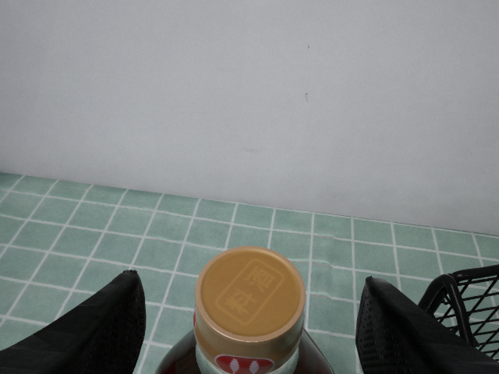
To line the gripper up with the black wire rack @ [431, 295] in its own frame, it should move 7.0 cm right and 1.9 cm down.
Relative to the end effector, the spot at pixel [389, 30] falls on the right.
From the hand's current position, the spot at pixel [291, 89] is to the right.
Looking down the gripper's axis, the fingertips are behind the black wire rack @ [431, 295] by 3.4 cm.
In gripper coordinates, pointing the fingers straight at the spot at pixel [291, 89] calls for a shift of 3.5 cm right and 3.5 cm up.
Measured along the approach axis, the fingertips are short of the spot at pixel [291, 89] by 29.7 cm.
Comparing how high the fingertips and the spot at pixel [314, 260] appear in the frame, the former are lower.
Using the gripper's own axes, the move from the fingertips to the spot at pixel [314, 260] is 6.6 cm right, 14.9 cm down and 29.3 cm forward.
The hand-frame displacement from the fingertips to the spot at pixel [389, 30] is 11.2 cm right, 8.6 cm up and 26.3 cm forward.
